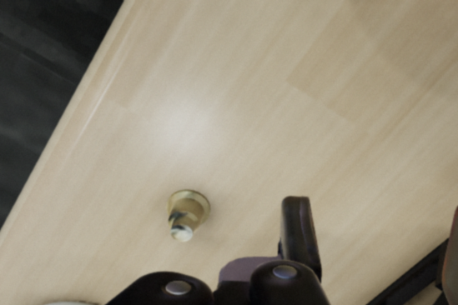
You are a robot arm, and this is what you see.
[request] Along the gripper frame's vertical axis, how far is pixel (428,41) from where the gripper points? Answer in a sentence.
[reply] The tool-frame vertical offset from the gripper line to pixel (428,41) comes out to 20 mm up.
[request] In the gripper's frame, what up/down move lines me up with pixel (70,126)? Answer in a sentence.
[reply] The gripper's vertical error to pixel (70,126), expressed in its own frame, is 22 mm down.
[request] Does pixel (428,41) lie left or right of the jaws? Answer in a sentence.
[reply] To center on pixel (428,41), the arm must translate right.
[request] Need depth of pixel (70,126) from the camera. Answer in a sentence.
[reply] Seen from the camera, pixel (70,126) lies at a depth of 315 mm.
